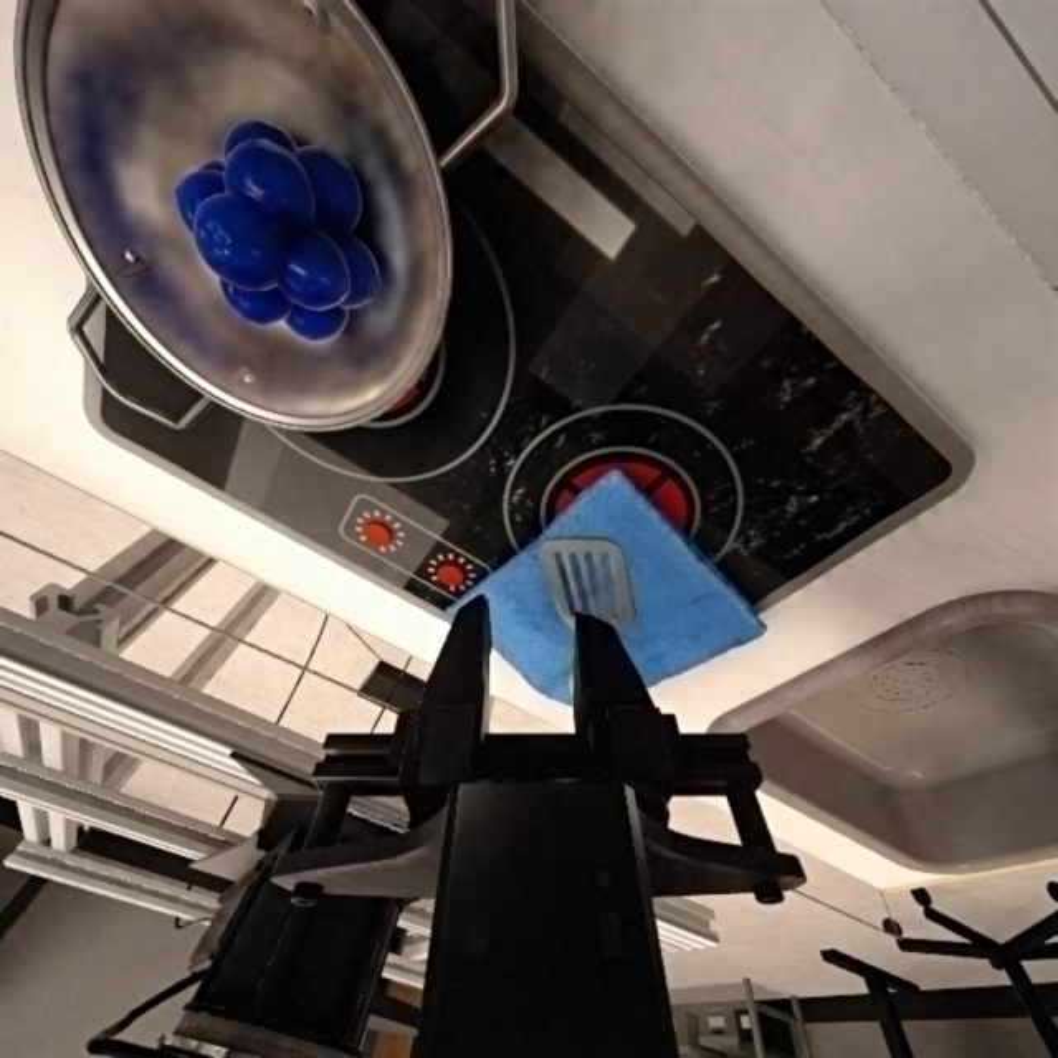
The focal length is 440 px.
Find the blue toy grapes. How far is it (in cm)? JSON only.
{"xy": [235, 210], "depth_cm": 9.5}
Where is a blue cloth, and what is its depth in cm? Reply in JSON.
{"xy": [701, 599], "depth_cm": 18.4}
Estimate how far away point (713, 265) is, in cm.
12.1
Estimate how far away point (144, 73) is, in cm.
10.2
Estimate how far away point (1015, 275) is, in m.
0.118
